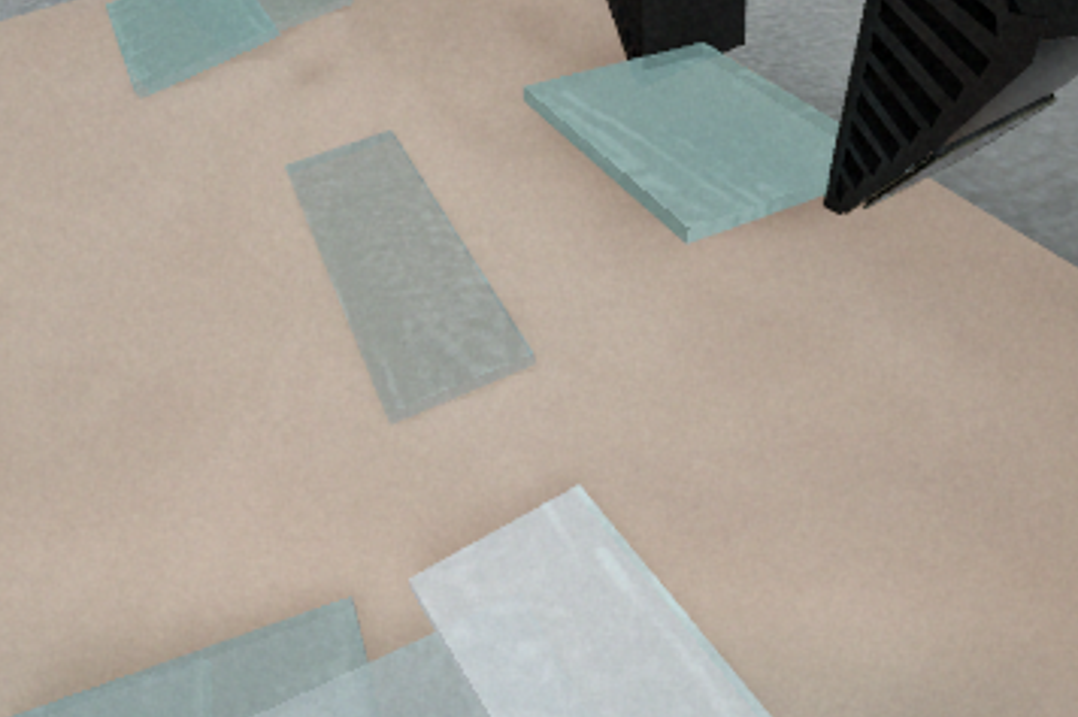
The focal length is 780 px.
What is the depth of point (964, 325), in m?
0.133
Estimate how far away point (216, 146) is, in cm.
20.2
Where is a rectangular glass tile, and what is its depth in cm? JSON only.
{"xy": [458, 331], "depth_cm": 14.2}
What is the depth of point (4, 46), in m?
0.264
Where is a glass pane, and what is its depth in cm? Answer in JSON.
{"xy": [761, 149], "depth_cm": 13.6}
